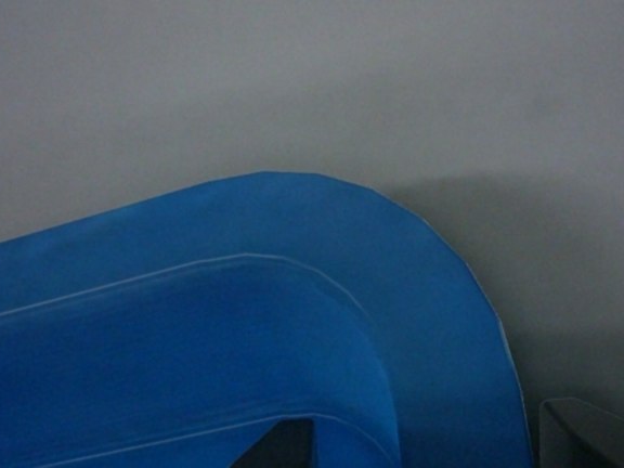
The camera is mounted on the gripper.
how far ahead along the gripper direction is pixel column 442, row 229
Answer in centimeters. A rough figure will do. about 5 centimeters
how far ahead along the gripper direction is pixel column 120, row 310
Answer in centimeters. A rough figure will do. about 2 centimeters
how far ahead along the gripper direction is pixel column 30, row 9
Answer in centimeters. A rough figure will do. about 13 centimeters
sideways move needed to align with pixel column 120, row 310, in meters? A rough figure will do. left by 0.04 meters
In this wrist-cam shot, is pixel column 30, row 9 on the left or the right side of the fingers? left
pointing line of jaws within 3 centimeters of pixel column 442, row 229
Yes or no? yes
